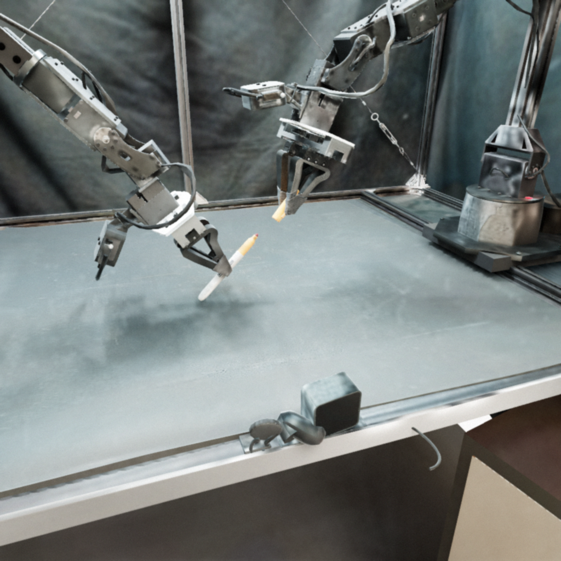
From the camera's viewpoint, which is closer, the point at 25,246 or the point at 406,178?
the point at 25,246

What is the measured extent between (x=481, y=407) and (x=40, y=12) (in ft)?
3.169

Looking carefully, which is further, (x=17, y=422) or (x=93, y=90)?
(x=93, y=90)

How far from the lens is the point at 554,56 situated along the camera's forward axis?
899 mm

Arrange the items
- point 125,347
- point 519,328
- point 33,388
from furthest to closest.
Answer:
point 519,328
point 125,347
point 33,388

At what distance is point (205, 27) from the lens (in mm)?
964

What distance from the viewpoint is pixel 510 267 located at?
29.95 inches

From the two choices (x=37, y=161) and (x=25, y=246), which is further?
(x=37, y=161)

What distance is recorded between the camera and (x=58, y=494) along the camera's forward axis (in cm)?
37.9

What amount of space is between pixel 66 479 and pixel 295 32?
0.963 m

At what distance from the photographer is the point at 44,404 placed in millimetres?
476

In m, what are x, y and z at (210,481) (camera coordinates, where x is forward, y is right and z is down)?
(0.411, -0.060, 0.173)

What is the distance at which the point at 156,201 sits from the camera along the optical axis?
0.590 meters

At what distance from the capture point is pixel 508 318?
646 mm

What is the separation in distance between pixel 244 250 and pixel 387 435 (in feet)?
1.036

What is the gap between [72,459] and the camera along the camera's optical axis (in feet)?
1.343

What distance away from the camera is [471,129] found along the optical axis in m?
1.071

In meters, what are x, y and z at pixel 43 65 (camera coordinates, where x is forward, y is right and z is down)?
(0.502, -0.249, -0.226)

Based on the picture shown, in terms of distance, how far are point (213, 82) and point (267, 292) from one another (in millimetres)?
543

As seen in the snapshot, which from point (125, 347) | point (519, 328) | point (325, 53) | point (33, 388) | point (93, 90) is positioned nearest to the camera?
point (33, 388)

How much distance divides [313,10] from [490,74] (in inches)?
15.59

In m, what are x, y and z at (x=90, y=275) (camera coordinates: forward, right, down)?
(0.762, -0.304, -0.007)

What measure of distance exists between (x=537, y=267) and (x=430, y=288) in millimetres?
227
